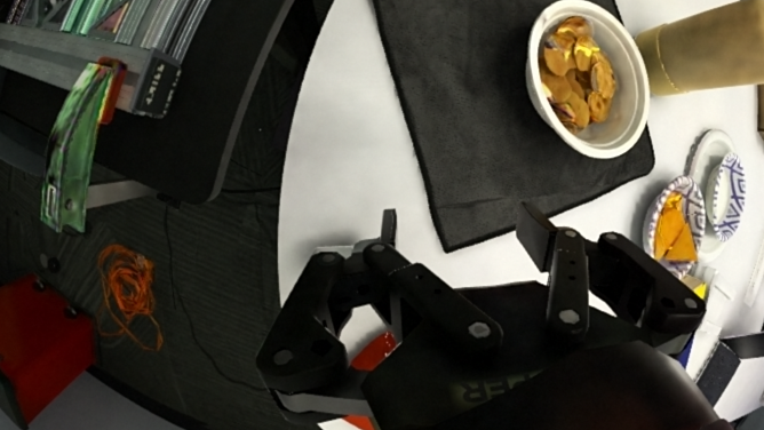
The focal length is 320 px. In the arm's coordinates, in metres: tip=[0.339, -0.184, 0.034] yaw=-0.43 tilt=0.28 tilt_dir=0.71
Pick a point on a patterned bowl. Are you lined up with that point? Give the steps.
Patterned bowl: at (692, 208)
Where the gripper would land: (414, 192)
Offset right in the image ~ 0.411 m
Offset up in the image ~ -0.042 m
Image right, in the arm's axes = (cos(yaw), sin(yaw)) = (cos(-0.43), sin(-0.43)) = (0.909, -0.417)
Image up, in the arm's axes = (-sin(yaw), cos(yaw)) = (0.417, 0.909)
Move = offset right * image right + offset up * image up = 0.411 * (0.909, -0.417) + (-0.042) * (0.417, 0.909) = (0.356, -0.210) m
Goal = tip + move = (0.339, -0.184) + (0.356, -0.210) = (0.695, -0.394) m
Length of the move = sqrt(0.356**2 + (-0.210)**2) = 0.413 m
Lined up (within 0.02 m)? 0.413 >= 0.02, so no
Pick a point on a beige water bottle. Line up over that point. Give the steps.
Beige water bottle: at (676, 61)
Where the gripper would land: (414, 192)
Offset right in the image ~ 0.299 m
Offset up in the image ~ 0.144 m
Image right, in the arm's axes = (cos(yaw), sin(yaw)) = (cos(-0.43), sin(-0.43)) = (0.909, -0.417)
Image up, in the arm's axes = (-sin(yaw), cos(yaw)) = (0.417, 0.909)
Move = offset right * image right + offset up * image up = 0.299 * (0.909, -0.417) + 0.144 * (0.417, 0.909) = (0.332, 0.006) m
Goal = tip + move = (0.339, -0.184) + (0.332, 0.006) = (0.671, -0.178) m
Length of the move = sqrt(0.332**2 + 0.006**2) = 0.332 m
Lined up already (within 0.02 m)? 0.332 >= 0.02, so no
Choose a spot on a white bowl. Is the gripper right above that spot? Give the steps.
White bowl: at (636, 106)
Where the gripper would land: (414, 192)
Offset right in the image ~ 0.230 m
Offset up in the image ~ 0.084 m
Image right, in the arm's axes = (cos(yaw), sin(yaw)) = (cos(-0.43), sin(-0.43)) = (0.909, -0.417)
Image up, in the arm's axes = (-sin(yaw), cos(yaw)) = (0.417, 0.909)
Move = offset right * image right + offset up * image up = 0.230 * (0.909, -0.417) + 0.084 * (0.417, 0.909) = (0.244, -0.020) m
Goal = tip + move = (0.339, -0.184) + (0.244, -0.020) = (0.583, -0.204) m
Length of the move = sqrt(0.244**2 + (-0.020)**2) = 0.245 m
Lined up (within 0.02 m)? 0.245 >= 0.02, so no
